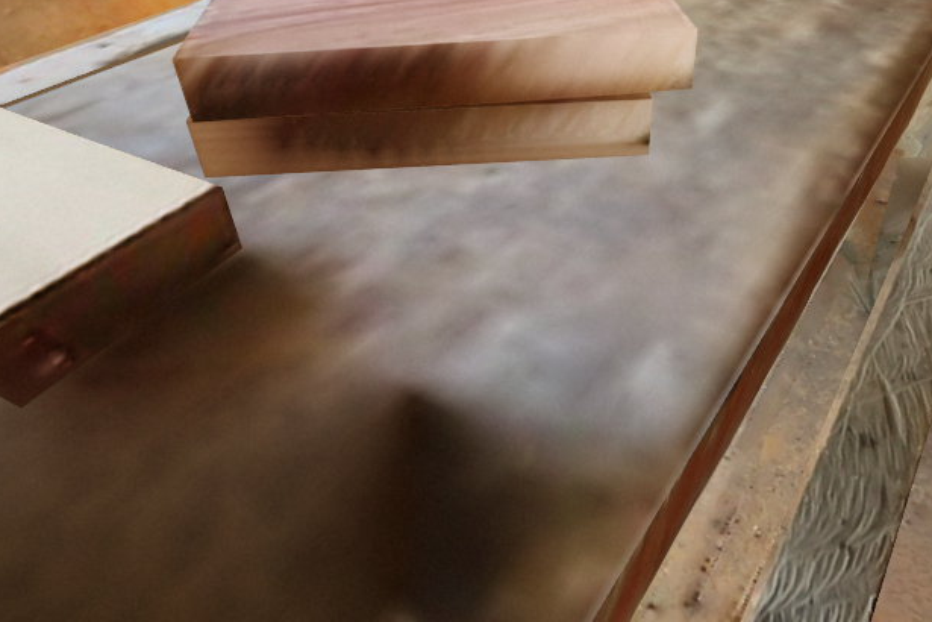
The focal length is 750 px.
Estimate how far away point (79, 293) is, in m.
0.19
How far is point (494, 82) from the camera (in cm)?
25.9
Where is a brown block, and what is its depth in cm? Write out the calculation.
Location: (370, 140)
Opposite edges: (194, 147), (651, 123)
Apparent size = sqrt((651 - 194)**2 + (147 - 123)**2) = 458 px
Actual size ~ 15.9 cm
Distance = focal length * actual size / apparent size = 750 * 15.9 / 458 = 26.0 cm
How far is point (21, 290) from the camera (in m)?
0.18
